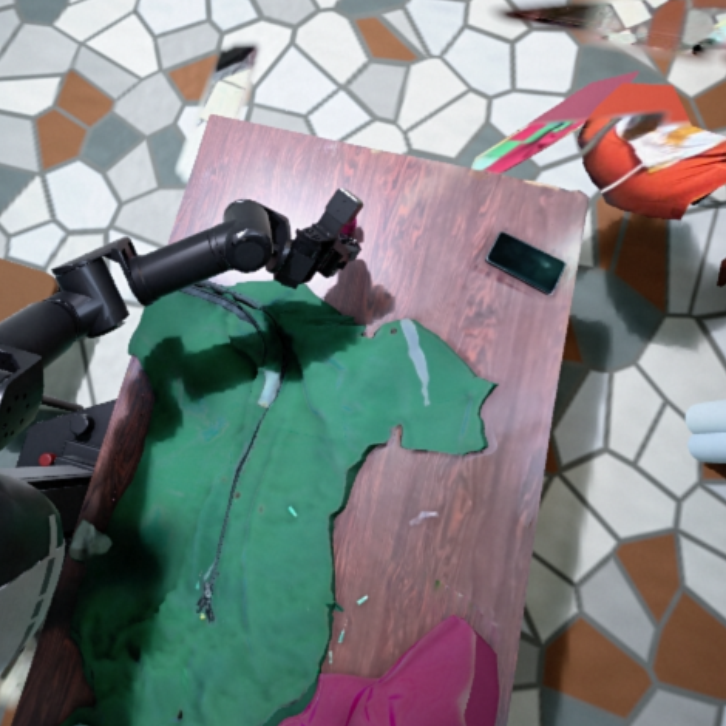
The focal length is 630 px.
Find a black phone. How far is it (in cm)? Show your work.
Position in the image: (542, 264)
Endpoints: (491, 246), (558, 280)
Size in the image = √((558 - 491)² + (280 - 246)²) = 75 px
Actual size ≈ 14.9 cm
Distance from the camera = focal length × actual size / size in the image = 630 × 14.9 / 75 = 125.2 cm
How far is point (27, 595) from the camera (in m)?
0.774
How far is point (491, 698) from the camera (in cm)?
108.7
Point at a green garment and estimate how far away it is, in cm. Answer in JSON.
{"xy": [232, 408], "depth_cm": 125.0}
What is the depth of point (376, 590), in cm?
115.6
